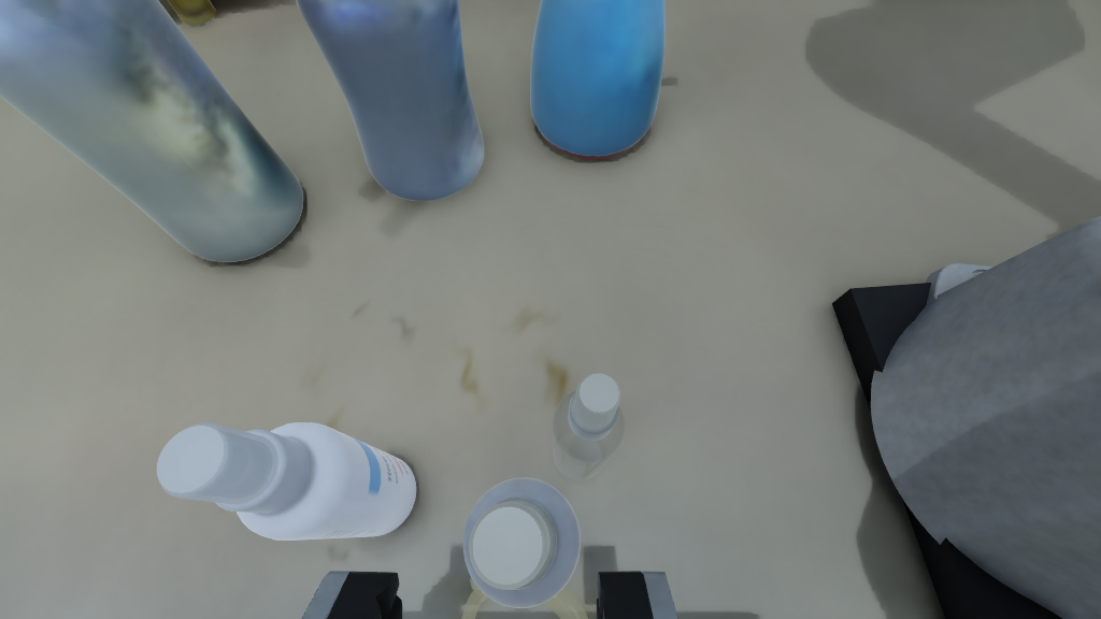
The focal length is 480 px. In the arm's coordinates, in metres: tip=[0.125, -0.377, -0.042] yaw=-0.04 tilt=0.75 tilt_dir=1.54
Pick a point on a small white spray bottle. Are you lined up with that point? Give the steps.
Small white spray bottle: pixel (351, 491)
Going straight down, the gripper lands at: (503, 582)
Error right in the image ≈ -0.055 m
Error up in the image ≈ 0.023 m
Image right, in the arm's axes = (cos(yaw), sin(yaw)) = (cos(-0.04), sin(-0.04)) = (0.999, -0.040)
Image up, in the arm's axes = (-sin(yaw), cos(yaw)) = (0.040, 0.999)
Move = error right · image right + error up · image up = -0.055 · (0.999, -0.040) + 0.023 · (0.040, 0.999) = (-0.054, 0.025) m
New position = tip + move = (0.125, -0.377) + (-0.054, 0.025) = (0.071, -0.352) m
Length of the move = √((-0.054)² + 0.025²) = 0.060 m
Lined up (within 0.02 m)? 0.060 ≥ 0.02, so no
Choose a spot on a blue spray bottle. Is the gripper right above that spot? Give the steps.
Blue spray bottle: pixel (587, 115)
Going straight down, the gripper lands at: (503, 582)
Error right in the image ≈ 0.033 m
Error up in the image ≈ 0.236 m
Image right, in the arm's axes = (cos(yaw), sin(yaw)) = (cos(-0.04), sin(-0.04)) = (0.999, -0.040)
Image up, in the arm's axes = (-sin(yaw), cos(yaw)) = (0.040, 0.999)
Move = error right · image right + error up · image up = 0.033 · (0.999, -0.040) + 0.236 · (0.040, 0.999) = (0.042, 0.234) m
New position = tip + move = (0.125, -0.377) + (0.042, 0.234) = (0.167, -0.143) m
Length of the move = √(0.042² + 0.234²) = 0.238 m
Lined up (within 0.02 m)? 0.238 ≥ 0.02, so no
